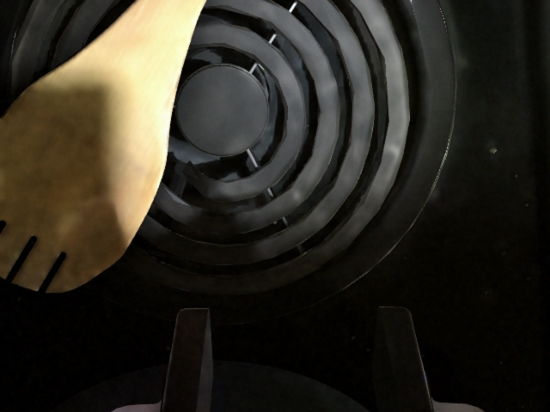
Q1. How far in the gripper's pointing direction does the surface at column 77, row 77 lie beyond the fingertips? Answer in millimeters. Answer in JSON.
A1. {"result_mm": 103}

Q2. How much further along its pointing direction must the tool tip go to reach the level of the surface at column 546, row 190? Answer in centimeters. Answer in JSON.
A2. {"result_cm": 12.3}

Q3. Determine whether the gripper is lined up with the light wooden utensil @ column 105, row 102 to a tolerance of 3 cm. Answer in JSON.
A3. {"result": false}

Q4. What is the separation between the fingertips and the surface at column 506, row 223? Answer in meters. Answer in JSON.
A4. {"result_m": 0.161}

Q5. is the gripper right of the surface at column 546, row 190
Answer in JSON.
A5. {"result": false}

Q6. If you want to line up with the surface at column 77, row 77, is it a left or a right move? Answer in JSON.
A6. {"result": "left"}

